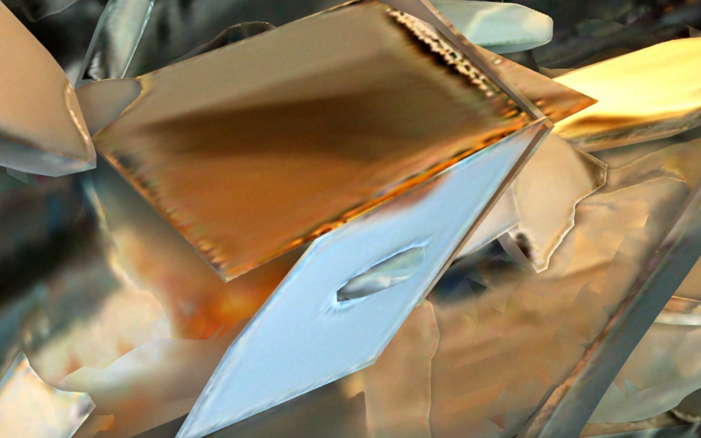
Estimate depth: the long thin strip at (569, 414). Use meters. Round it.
0.22

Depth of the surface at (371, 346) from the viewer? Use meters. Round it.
0.23

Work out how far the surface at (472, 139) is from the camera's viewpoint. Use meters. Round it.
0.18

